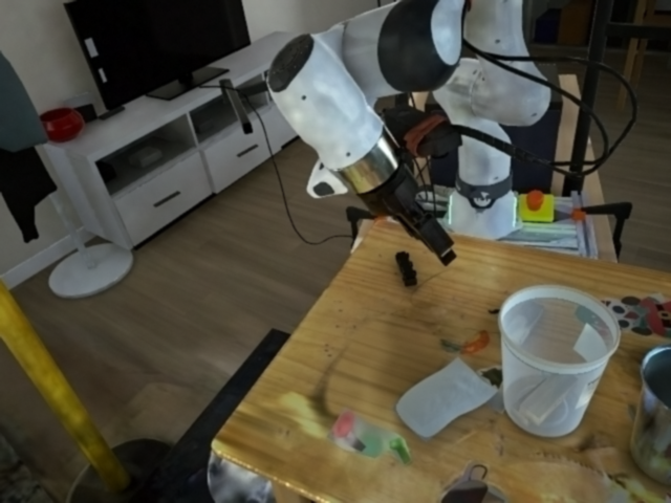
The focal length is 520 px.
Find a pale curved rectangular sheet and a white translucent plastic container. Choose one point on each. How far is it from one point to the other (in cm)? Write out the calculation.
Pale curved rectangular sheet: at (455, 386), depth ≈ 62.1 cm
White translucent plastic container: at (554, 336), depth ≈ 60.6 cm
Offset in the image plane ≈ 12.6 cm
Depth offset = 62.1 − 60.6 = 1.5 cm
Distance = √(offset in the image plane² + depth offset²) = √(12.6² + 1.5²) = 12.7 cm
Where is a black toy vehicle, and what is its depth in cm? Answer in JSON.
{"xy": [409, 280], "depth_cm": 79.7}
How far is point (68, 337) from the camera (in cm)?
221.3
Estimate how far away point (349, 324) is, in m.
0.757
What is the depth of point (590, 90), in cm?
120.0
